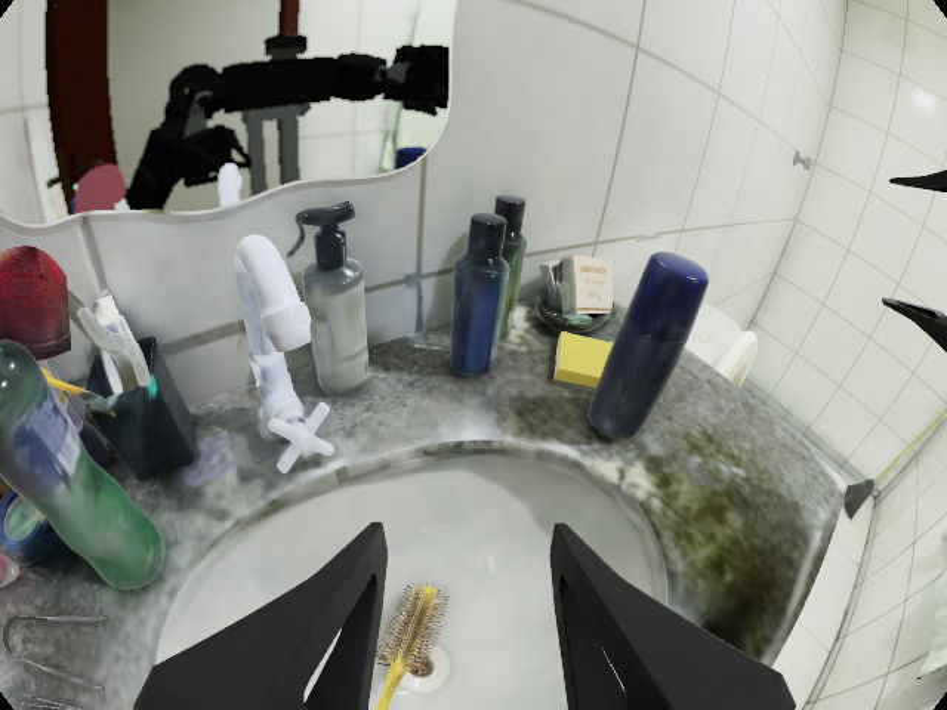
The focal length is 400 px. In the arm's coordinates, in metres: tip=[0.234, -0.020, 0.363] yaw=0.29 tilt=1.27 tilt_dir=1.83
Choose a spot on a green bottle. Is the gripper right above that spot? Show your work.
Green bottle: pixel (135, 543)
Spot straight below the gripper: (438, 668)
Offset right in the image: about -0.205 m
Offset up in the image: about 0.009 m
Image right, in the arm's axes = (cos(yaw), sin(yaw)) = (cos(0.29), sin(0.29)) = (0.958, 0.286)
Image up, in the arm's axes = (-sin(yaw), cos(yaw)) = (-0.286, 0.958)
Move = offset right * image right + offset up * image up = -0.205 * (0.958, 0.286) + 0.009 * (-0.286, 0.958) = (-0.199, -0.050) m
Target = tip + move = (0.234, -0.020) + (-0.199, -0.050) = (0.035, -0.070) m
Length of the move = sqrt((-0.199)^2 + (-0.050)^2) = 0.205 m
Lined up (within 0.02 m)? 0.205 >= 0.02, so no
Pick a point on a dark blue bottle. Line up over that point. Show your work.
Dark blue bottle: pixel (645, 360)
Spot straight below the gripper: (438, 668)
Offset right in the image: about 0.140 m
Offset up in the image: about 0.174 m
Image right, in the arm's axes = (cos(yaw), sin(yaw)) = (cos(0.29), sin(0.29)) = (0.958, 0.286)
Image up, in the arm's axes = (-sin(yaw), cos(yaw)) = (-0.286, 0.958)
Move = offset right * image right + offset up * image up = 0.140 * (0.958, 0.286) + 0.174 * (-0.286, 0.958) = (0.084, 0.207) m
Target = tip + move = (0.234, -0.020) + (0.084, 0.207) = (0.318, 0.187) m
Length of the move = sqrt(0.084^2 + 0.207^2) = 0.223 m
Lined up to begin with (within 0.02 m)? 0.223 >= 0.02, so no
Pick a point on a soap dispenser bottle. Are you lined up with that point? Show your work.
Soap dispenser bottle: pixel (342, 320)
Spot straight below the gripper: (438, 668)
Offset right in the image: about -0.096 m
Offset up in the image: about 0.205 m
Image right, in the arm's axes = (cos(yaw), sin(yaw)) = (cos(0.29), sin(0.29)) = (0.958, 0.286)
Image up, in the arm's axes = (-sin(yaw), cos(yaw)) = (-0.286, 0.958)
Move = offset right * image right + offset up * image up = -0.096 * (0.958, 0.286) + 0.205 * (-0.286, 0.958) = (-0.151, 0.169) m
Target = tip + move = (0.234, -0.020) + (-0.151, 0.169) = (0.083, 0.149) m
Length of the move = sqrt((-0.151)^2 + 0.169^2) = 0.227 m
Lined up (within 0.02 m)? 0.227 >= 0.02, so no
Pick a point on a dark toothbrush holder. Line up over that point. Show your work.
Dark toothbrush holder: pixel (163, 431)
Spot straight below the gripper: (438, 668)
Offset right in the image: about -0.223 m
Offset up in the image: about 0.098 m
Image right, in the arm's axes = (cos(yaw), sin(yaw)) = (cos(0.29), sin(0.29)) = (0.958, 0.286)
Image up, in the arm's axes = (-sin(yaw), cos(yaw)) = (-0.286, 0.958)
Move = offset right * image right + offset up * image up = -0.223 * (0.958, 0.286) + 0.098 * (-0.286, 0.958) = (-0.242, 0.030) m
Target = tip + move = (0.234, -0.020) + (-0.242, 0.030) = (-0.008, 0.010) m
Length of the move = sqrt((-0.242)^2 + 0.030^2) = 0.244 m
Lined up to begin with (within 0.02 m)? 0.244 >= 0.02, so no
